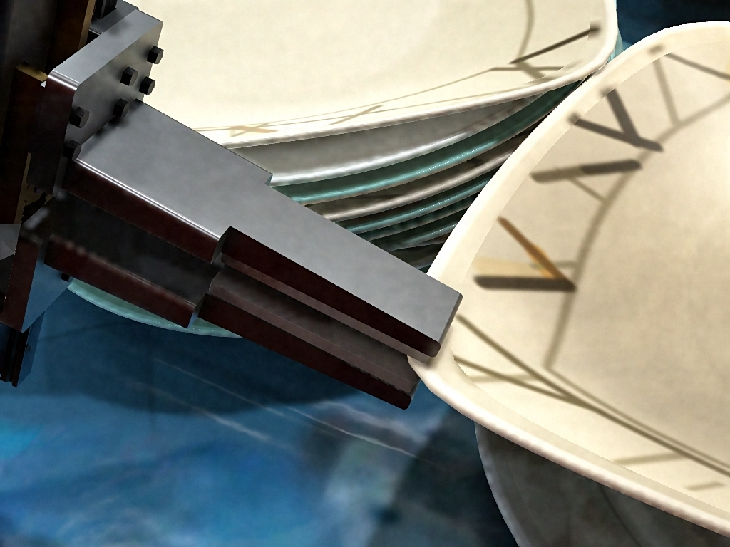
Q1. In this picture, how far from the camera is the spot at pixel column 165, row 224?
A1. 23.5 cm.

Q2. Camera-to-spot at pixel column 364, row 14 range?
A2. 42.4 cm.

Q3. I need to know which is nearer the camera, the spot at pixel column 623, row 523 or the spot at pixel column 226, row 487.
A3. The spot at pixel column 623, row 523.

